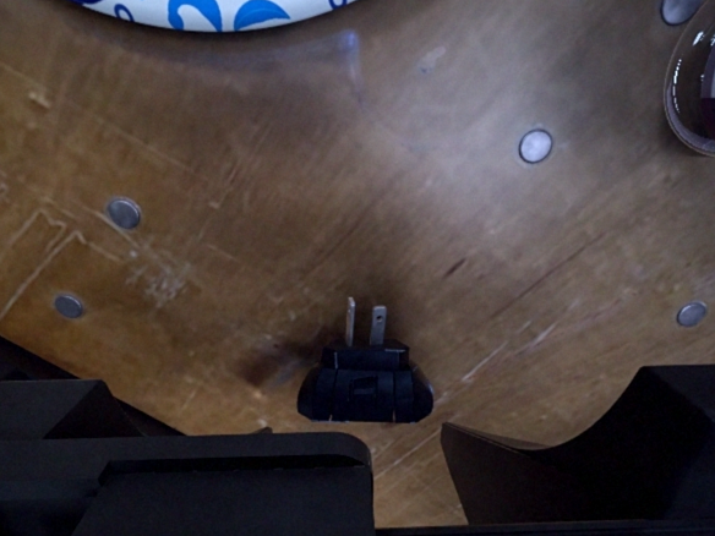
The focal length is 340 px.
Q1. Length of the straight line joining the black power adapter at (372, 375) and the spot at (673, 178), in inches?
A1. 6.1 inches or so.

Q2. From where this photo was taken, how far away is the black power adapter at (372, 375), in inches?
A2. Looks like 6.2 inches.

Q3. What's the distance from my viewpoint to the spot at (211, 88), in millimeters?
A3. It's 131 millimeters away.

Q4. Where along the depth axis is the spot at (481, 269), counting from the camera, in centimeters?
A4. It's 16.6 centimeters away.

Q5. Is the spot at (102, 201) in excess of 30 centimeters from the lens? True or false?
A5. False.

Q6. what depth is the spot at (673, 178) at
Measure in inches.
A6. Its depth is about 5.8 inches.

